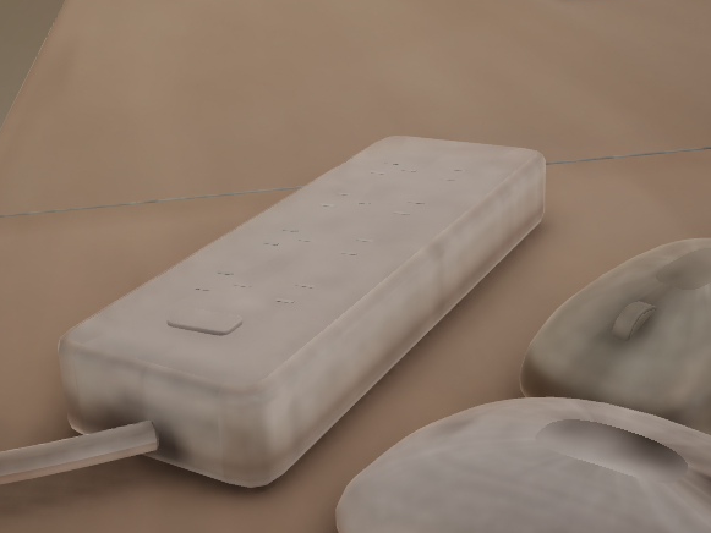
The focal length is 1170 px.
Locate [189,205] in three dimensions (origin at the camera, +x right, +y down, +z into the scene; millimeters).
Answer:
(-78, -28, 546)

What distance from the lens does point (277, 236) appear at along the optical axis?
41.3 centimetres

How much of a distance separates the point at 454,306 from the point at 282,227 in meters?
0.069

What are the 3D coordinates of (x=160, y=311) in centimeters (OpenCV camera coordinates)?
(-5.9, 1.4, 35.6)

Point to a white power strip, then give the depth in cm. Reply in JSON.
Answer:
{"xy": [305, 263], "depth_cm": 38.8}

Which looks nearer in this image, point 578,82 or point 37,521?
point 37,521

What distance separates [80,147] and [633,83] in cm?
33.7

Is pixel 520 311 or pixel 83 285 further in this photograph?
pixel 83 285

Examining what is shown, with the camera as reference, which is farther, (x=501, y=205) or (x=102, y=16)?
(x=102, y=16)

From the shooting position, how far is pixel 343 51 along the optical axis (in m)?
0.863

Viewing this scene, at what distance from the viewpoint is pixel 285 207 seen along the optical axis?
44.3 cm

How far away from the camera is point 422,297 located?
0.392m

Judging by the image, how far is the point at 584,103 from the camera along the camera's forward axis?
68.9cm

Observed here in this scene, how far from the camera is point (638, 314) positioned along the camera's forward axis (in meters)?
0.333

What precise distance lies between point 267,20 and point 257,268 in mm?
657

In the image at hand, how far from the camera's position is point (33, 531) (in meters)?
0.303

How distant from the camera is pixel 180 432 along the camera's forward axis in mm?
320

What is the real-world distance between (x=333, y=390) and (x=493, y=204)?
0.435ft
